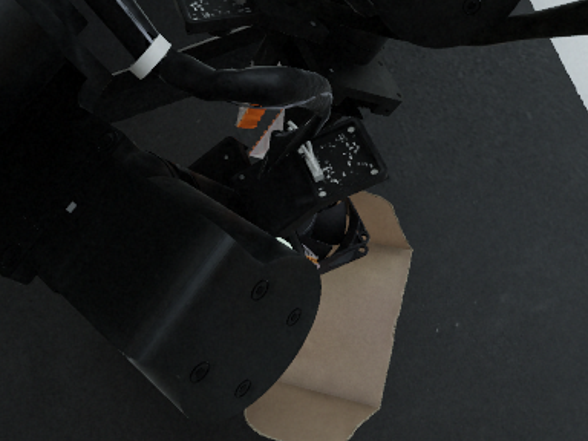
Q1. Say how much deeper the spot at pixel 71,346 sits than the spot at pixel 310,192. Answer in centimeters.
A1. The gap is 35.1 centimetres.

Q2. How far off is the spot at pixel 403,267 from whoever took this picture in centimeters?
A2. Looks like 51.7 centimetres.

Q3. Find the distance between the spot at pixel 130,239 and the camera. Answer in centimeters.
A3. I'd estimate 12.8 centimetres.

Q4. If I'm looking through this camera, how far away is the spot at pixel 17,150 in centimeters?
A4. It's about 16.1 centimetres away.

Q5. What's the distance to the spot at pixel 176,144 from the camera position in centimeters?
A5. 64.2 centimetres, roughly.

Q6. Measure how far the spot at pixel 45,311 and the spot at pixel 71,346 are from each other. Answer in centimeters.
A6. 5.1 centimetres or so.

Q7. i need the depth for the spot at pixel 45,311
Answer in centimeters.
A7. The camera is 59.8 centimetres from the spot at pixel 45,311.

Q8. What's the spatial distance between the spot at pixel 130,239 and the spot at pixel 176,144 in centimeters?
A8. Roughly 53.3 centimetres.

